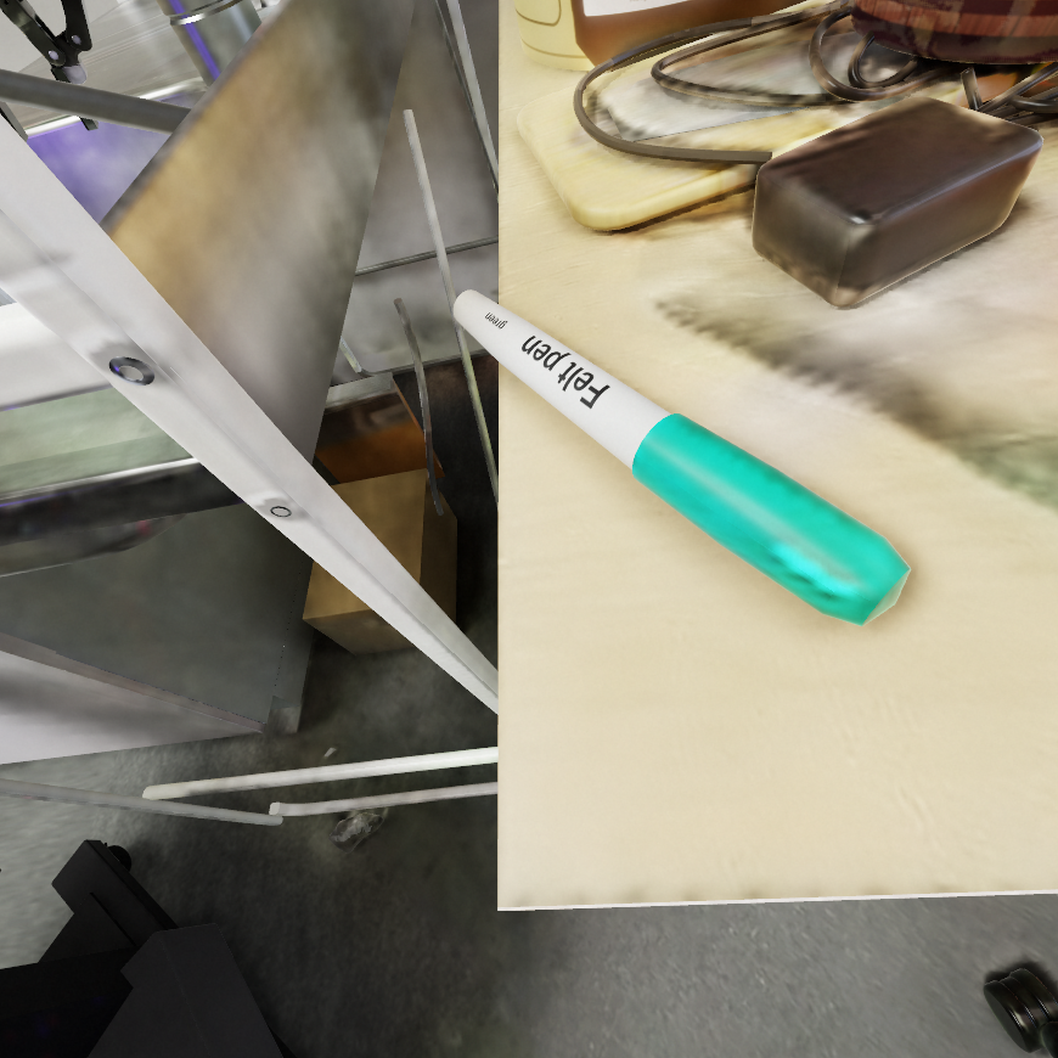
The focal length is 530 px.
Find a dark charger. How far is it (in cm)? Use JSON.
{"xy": [896, 223], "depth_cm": 12.5}
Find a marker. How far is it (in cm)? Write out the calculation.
Location: (541, 359)
Edge pixels: (537, 393), (569, 348)
Span in pixels = sqrt((569 - 537)**2 + (393 - 348)**2) = 55 px
Actual span ~ 1.4 cm
Depth = focal length * actual span / span in pixels = 530 * 1.4 / 55 = 13.5 cm
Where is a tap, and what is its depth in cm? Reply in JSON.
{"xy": [206, 0], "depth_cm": 26.1}
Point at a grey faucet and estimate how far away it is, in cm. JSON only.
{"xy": [50, 93], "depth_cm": 22.6}
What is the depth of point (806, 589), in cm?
9.2
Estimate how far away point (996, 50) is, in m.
0.167
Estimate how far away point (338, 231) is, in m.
0.257
